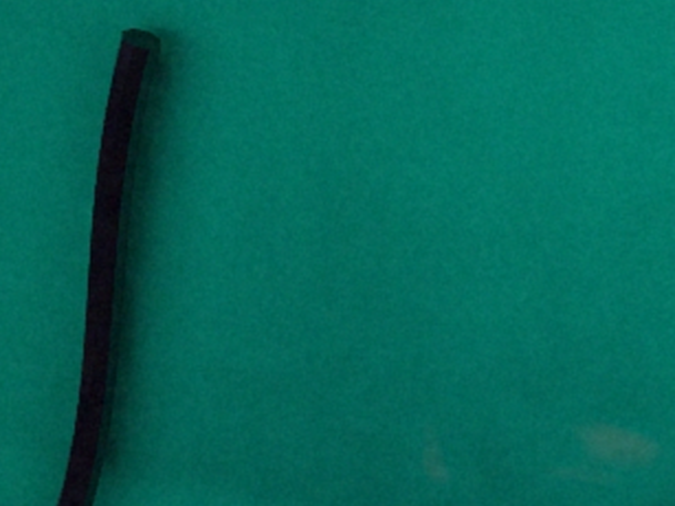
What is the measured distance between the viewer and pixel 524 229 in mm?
162

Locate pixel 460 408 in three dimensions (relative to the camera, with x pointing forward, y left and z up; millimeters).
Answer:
(174, -13, -16)

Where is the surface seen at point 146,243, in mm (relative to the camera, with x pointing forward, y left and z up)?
(179, 20, 1)

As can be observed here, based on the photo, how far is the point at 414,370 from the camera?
0.174 metres

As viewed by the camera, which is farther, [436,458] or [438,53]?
[436,458]

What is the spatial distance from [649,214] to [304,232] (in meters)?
0.036

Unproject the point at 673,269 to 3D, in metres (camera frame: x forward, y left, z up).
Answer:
(0.158, -0.032, -0.002)

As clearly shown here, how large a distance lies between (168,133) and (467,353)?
1.49 inches

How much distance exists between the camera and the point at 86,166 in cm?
17.7

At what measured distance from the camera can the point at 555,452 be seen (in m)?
0.172

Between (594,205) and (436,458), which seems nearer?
(594,205)

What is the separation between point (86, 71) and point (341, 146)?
28 millimetres

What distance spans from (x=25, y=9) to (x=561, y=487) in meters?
0.074

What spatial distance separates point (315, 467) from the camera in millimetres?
185

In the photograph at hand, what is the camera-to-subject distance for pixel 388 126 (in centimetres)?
16.2

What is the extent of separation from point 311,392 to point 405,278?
0.019m

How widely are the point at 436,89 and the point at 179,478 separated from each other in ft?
0.197

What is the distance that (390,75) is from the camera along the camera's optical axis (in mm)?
160

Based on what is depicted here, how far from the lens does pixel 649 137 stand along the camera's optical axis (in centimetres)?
15.3

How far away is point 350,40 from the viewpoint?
15.9 centimetres
